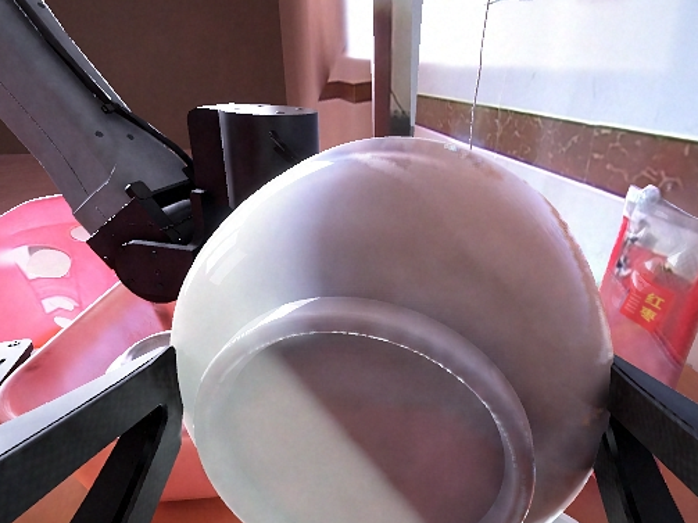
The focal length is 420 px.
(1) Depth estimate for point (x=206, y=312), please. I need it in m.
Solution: about 0.092 m
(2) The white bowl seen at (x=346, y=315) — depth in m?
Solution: about 0.072 m
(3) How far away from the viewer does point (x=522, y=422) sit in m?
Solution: about 0.071 m
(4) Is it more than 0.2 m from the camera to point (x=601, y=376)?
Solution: no
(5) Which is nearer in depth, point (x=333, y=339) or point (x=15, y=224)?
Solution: point (x=333, y=339)
